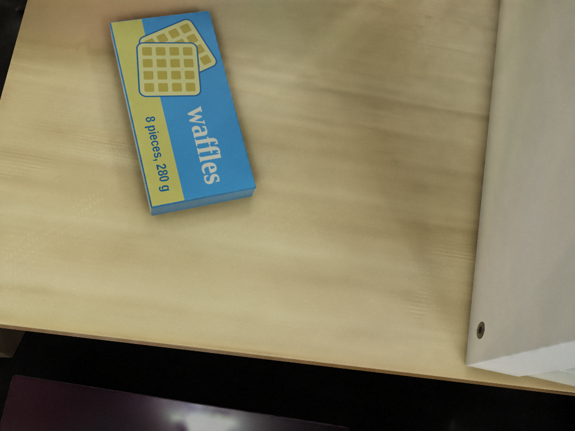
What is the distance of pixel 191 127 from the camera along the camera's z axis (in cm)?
43.2

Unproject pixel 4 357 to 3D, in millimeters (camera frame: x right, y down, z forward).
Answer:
(-508, 255, 1185)

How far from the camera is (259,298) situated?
0.423 meters

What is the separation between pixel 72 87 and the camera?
1.463ft

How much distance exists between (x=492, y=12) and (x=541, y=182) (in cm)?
20.1

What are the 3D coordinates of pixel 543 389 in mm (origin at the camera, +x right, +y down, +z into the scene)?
(170, 116, 440)

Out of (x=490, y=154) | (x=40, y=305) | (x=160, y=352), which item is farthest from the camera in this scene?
(x=160, y=352)

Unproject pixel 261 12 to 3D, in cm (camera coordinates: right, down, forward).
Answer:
(-1.9, -15.1, 48.9)

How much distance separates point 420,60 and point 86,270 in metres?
0.286

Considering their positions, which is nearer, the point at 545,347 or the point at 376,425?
the point at 545,347

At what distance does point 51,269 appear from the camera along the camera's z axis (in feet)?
1.335

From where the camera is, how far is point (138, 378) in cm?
121.2

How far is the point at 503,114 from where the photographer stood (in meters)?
0.465

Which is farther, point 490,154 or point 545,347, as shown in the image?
point 490,154

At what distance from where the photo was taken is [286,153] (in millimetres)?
457

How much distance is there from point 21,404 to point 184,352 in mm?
468

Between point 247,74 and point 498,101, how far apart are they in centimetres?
18.3

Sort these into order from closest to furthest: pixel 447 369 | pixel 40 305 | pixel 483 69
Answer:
pixel 40 305 → pixel 447 369 → pixel 483 69

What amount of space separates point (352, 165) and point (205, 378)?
0.863m

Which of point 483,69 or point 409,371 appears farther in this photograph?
point 483,69

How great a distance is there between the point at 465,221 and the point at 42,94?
0.989ft

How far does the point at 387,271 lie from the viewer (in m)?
0.443

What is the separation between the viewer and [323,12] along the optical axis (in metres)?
0.498
